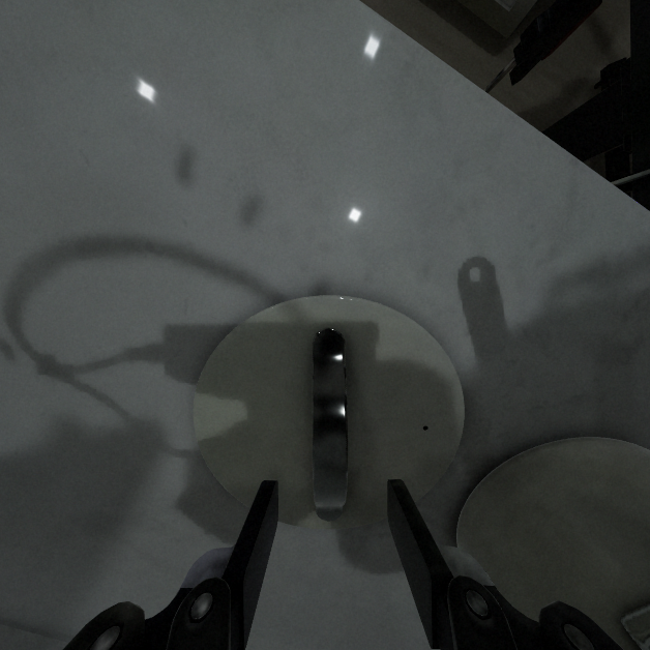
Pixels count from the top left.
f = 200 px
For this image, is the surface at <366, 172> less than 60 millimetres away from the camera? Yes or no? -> no
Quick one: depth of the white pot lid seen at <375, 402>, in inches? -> 6 inches
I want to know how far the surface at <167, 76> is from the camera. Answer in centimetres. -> 11 centimetres
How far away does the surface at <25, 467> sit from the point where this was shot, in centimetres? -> 17 centimetres
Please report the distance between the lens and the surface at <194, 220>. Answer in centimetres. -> 13 centimetres
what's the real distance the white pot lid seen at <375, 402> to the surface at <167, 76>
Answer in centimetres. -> 23 centimetres
